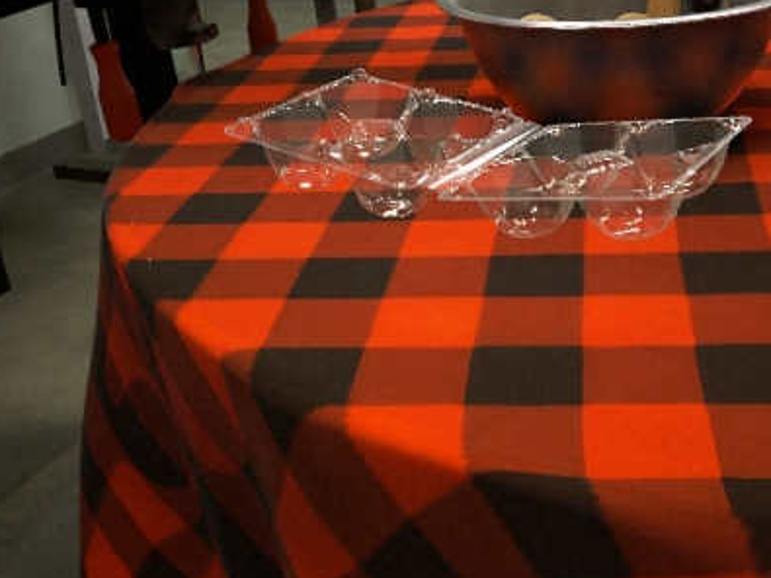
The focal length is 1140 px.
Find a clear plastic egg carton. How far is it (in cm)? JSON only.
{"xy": [432, 145], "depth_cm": 54.2}
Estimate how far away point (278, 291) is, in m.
0.47
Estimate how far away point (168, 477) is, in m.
0.61
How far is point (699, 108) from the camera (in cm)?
58.9
